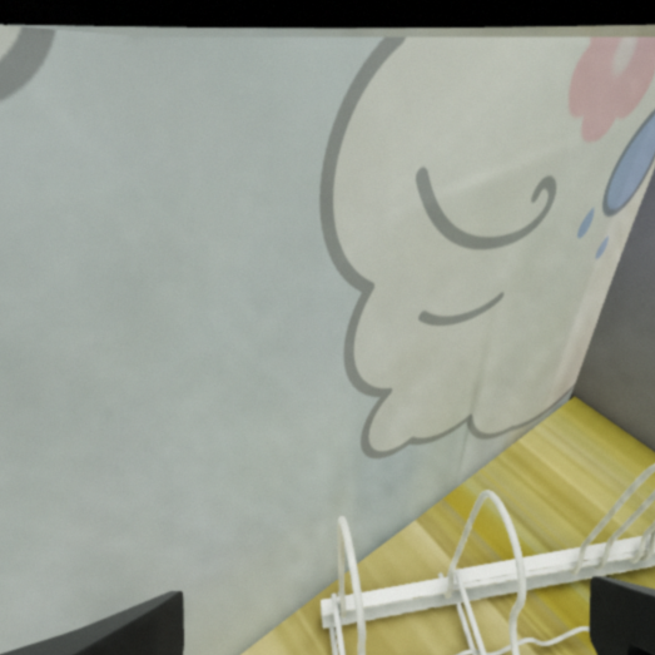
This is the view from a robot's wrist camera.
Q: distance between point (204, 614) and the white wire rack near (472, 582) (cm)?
about 19.2cm

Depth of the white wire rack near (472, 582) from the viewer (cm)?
about 37.9cm

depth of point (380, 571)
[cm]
about 41.8cm

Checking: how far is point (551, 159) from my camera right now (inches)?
about 10.6in

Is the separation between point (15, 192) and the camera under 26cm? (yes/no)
yes

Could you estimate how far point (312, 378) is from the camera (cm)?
about 24.6cm

